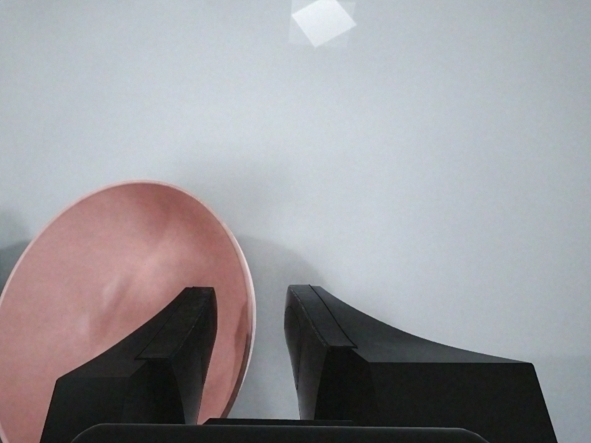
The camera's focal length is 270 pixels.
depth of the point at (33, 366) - 0.122 m
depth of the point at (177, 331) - 0.078 m
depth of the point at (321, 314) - 0.081 m
